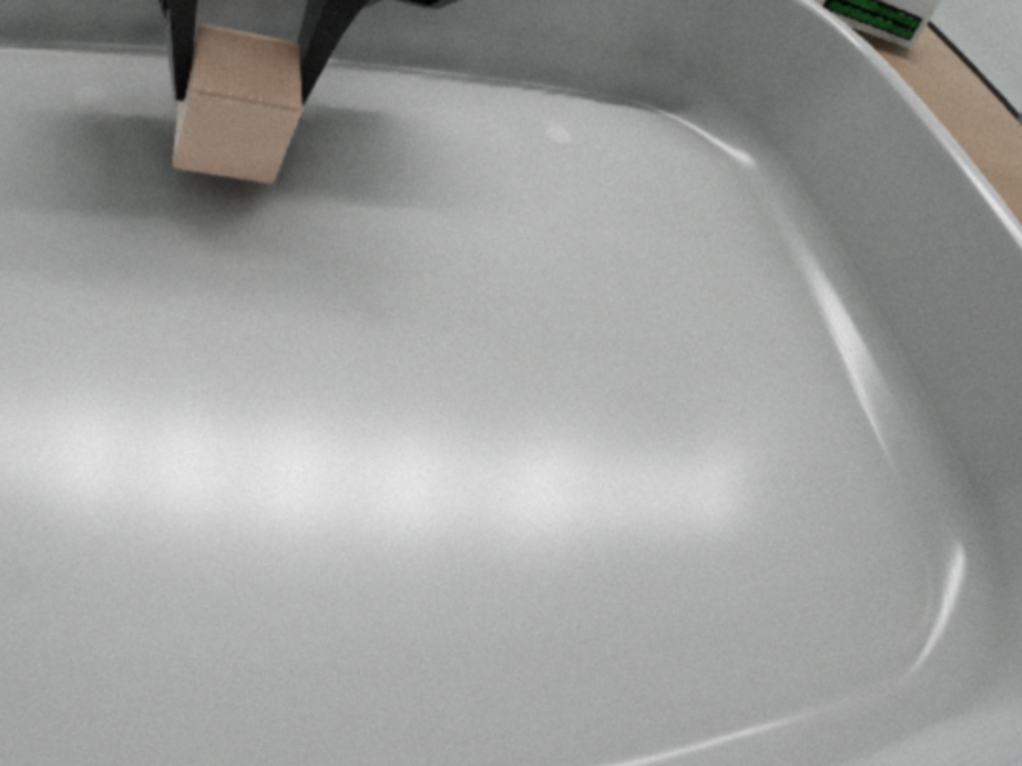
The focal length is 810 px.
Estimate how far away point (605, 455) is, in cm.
29.8
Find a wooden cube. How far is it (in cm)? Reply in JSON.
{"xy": [234, 74], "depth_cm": 31.0}
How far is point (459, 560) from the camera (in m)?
0.256
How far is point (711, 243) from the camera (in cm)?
40.6
